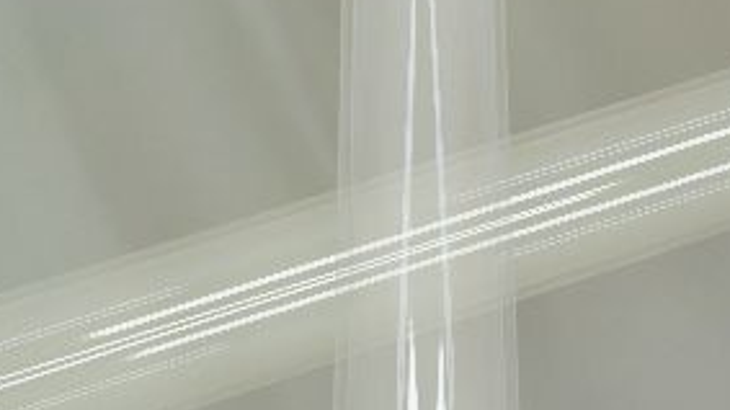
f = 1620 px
[INFO] the surface at (589, 34) depth (from camera): 161mm
[INFO] the surface at (264, 174) depth (from camera): 156mm
[INFO] camera depth of the surface at (713, 1): 163mm
[INFO] depth of the surface at (39, 256): 153mm
